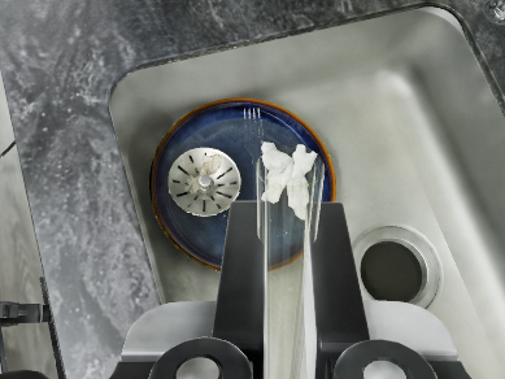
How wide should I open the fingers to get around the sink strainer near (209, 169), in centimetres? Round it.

8 cm

